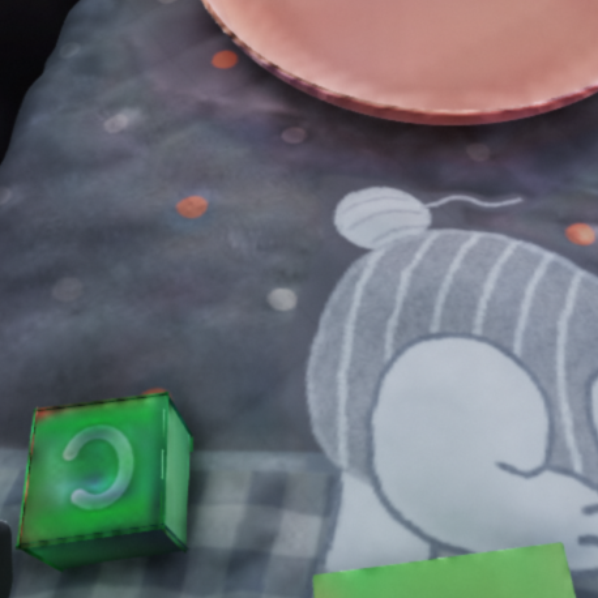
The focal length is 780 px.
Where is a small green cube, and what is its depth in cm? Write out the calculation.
Pixel: (119, 481)
Endpoints: (23, 492), (189, 472)
Apparent span = √((189 − 23)² + (492 − 472)²) = 167 px
Physical span ≈ 4.0 cm
Depth = focal length × physical span ÷ apparent span = 780 × 4.0 ÷ 167 = 18.7 cm
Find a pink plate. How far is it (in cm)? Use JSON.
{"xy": [394, 0], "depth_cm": 31.5}
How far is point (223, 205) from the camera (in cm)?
25.4
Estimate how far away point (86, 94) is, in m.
0.28
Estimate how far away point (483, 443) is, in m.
0.21
